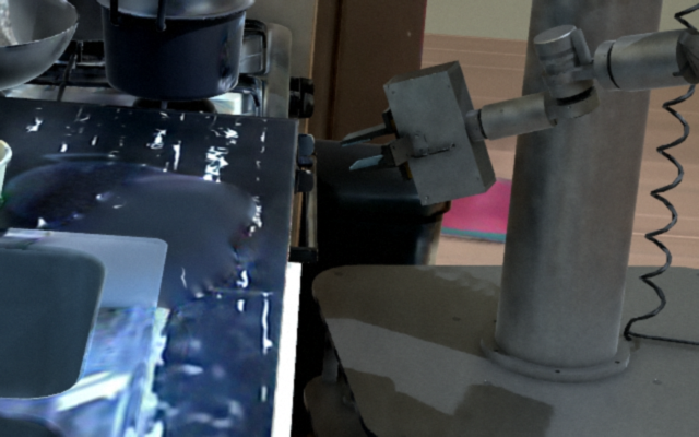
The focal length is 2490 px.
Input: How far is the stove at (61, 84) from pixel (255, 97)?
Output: 0.7 feet
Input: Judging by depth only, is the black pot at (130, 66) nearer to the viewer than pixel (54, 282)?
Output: No
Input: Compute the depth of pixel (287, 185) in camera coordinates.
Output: 8.5 feet
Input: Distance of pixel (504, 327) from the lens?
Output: 10.3 feet
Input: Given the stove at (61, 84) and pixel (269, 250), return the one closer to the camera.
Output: Pixel (269, 250)
